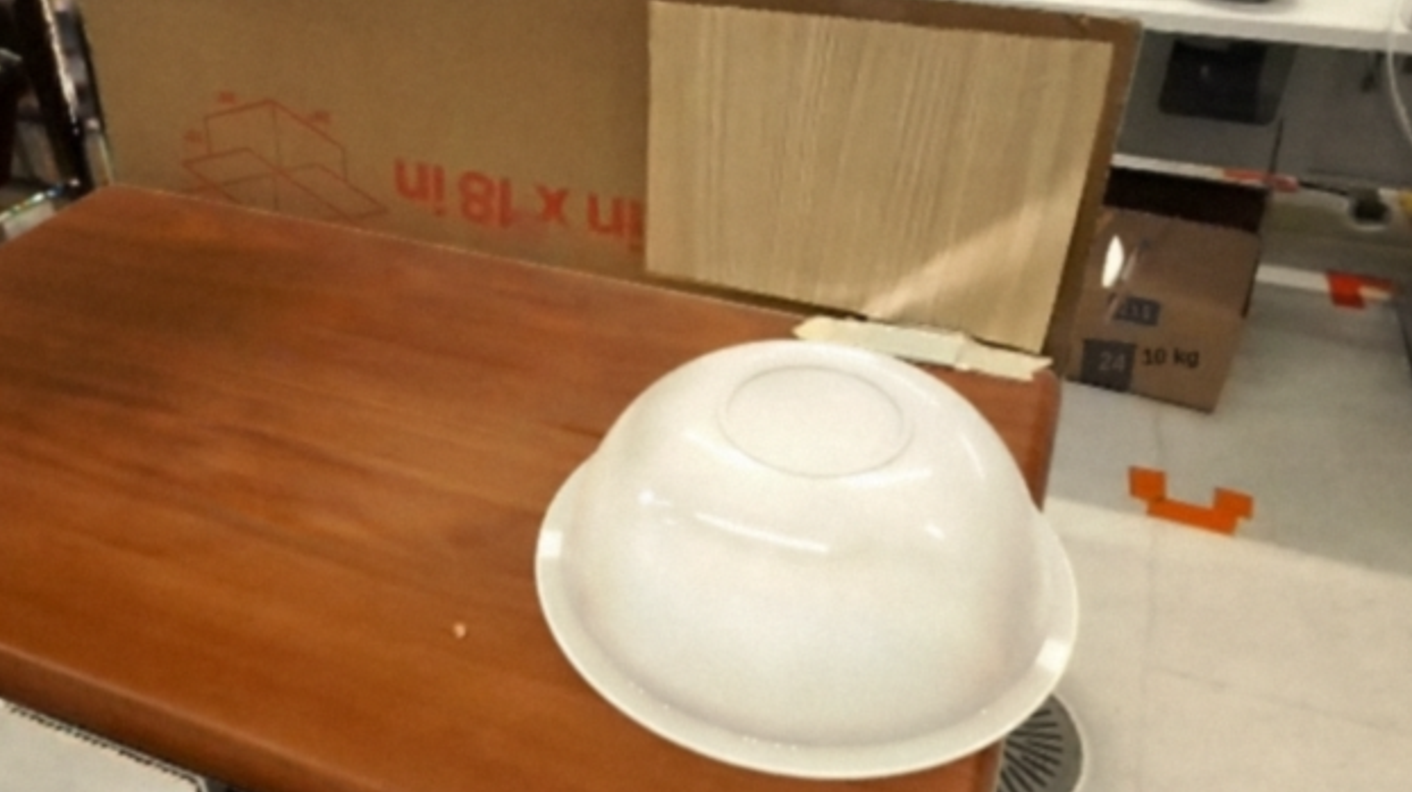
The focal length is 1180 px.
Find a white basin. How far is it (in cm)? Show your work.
Position in the image: (754, 511)
Edges: (622, 414), (1007, 732)
Size in the image = sqrt((1007 - 622)^2 + (732 - 414)^2) = 499 px
True size ≈ 17.4 cm
Depth = focal length * true size / size in the image = 1180 * 17.4 / 499 = 41.1 cm
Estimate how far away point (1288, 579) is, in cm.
152.8
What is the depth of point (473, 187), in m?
0.683
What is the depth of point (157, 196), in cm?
75.5
